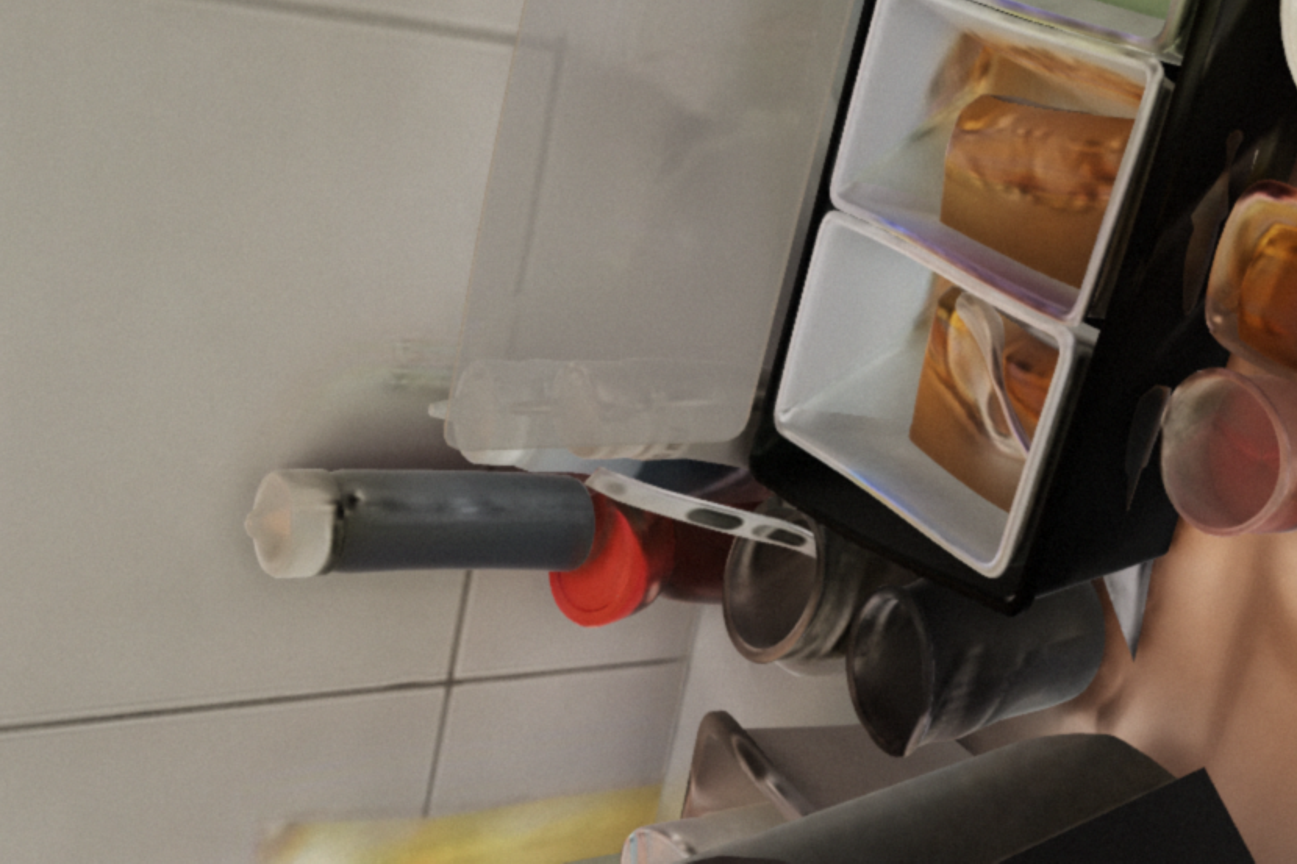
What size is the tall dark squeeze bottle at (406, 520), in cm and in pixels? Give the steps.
True size ~ 14.9 cm
Edges: (245, 524), (595, 516)
Size in pixels = sqrt((595 - 245)**2 + (524 - 516)**2) = 350 px
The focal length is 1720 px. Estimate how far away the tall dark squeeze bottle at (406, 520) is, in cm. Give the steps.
Depth = focal length * true size / size in pixels = 1720 * 14.9 / 350 = 73.2 cm
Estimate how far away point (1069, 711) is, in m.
0.679
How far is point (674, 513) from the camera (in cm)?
66.6
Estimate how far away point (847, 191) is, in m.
0.648
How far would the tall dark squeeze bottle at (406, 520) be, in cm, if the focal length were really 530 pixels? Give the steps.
Depth = focal length * true size / size in pixels = 530 * 14.9 / 350 = 22.6 cm
